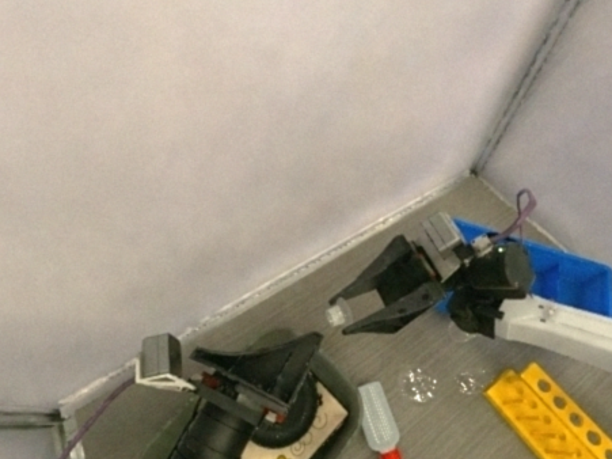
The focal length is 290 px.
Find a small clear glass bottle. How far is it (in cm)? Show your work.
Location: (479, 378)
Endpoints: (454, 380), (490, 380)
Size in the image = 490 - 454 = 36 px
Physical size ≈ 7.1 cm
Depth = focal length * physical size / size in the image = 290 * 7.1 / 36 = 57.2 cm
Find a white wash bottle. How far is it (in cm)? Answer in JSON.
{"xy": [383, 429], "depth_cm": 50.4}
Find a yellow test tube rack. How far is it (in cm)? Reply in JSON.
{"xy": [533, 409], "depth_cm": 55.8}
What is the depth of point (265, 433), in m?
0.536
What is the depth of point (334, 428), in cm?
53.2
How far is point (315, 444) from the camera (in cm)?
52.7
